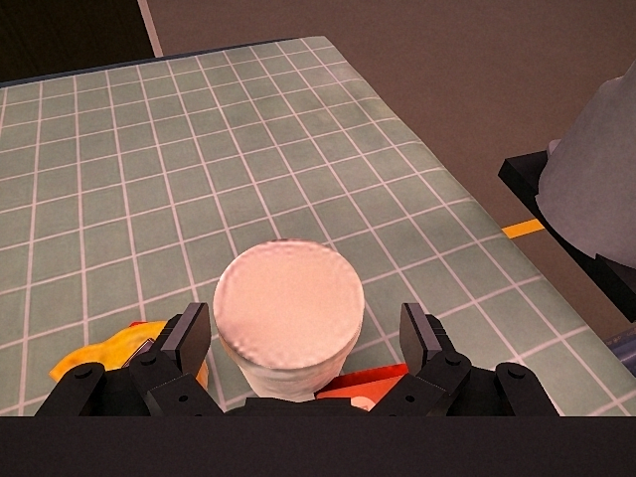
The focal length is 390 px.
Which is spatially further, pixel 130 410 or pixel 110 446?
pixel 130 410

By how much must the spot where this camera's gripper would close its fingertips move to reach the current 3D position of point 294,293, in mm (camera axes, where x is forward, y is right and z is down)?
(21, -6, -6)

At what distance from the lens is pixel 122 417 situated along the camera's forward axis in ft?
0.071

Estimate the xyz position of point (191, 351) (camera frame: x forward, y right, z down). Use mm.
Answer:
(151, -48, 43)

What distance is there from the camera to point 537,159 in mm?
376

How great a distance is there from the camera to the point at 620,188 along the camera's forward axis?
10.92 inches

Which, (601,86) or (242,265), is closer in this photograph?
(242,265)

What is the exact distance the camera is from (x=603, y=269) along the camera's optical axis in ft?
0.986

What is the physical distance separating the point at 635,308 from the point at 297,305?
0.253m

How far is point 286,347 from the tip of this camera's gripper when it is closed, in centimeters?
1.8

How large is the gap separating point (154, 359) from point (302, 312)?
0.081m

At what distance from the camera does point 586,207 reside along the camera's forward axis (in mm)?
300

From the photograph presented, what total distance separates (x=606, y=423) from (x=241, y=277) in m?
0.195

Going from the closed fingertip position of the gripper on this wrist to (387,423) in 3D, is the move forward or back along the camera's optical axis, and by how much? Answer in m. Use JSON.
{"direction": "back", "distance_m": 0.161}

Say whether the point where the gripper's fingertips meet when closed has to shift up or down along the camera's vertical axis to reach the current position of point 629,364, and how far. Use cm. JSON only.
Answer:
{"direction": "down", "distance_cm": 16.1}

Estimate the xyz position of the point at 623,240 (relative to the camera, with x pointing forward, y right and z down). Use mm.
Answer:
(289, 224, 2)

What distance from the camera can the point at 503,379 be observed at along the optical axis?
12.2cm

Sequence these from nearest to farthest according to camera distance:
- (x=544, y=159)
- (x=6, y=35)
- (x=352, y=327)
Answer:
(x=352, y=327) → (x=544, y=159) → (x=6, y=35)

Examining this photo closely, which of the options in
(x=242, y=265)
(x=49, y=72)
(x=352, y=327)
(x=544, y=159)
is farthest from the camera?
(x=49, y=72)

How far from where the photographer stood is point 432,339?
0.144 metres

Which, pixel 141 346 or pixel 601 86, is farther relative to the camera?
pixel 601 86

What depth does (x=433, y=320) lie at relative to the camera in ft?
0.536

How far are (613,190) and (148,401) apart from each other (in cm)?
32.0

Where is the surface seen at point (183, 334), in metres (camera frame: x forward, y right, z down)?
(0.147, -0.050, 0.036)

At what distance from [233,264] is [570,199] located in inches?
10.56

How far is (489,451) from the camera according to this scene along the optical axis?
20 mm
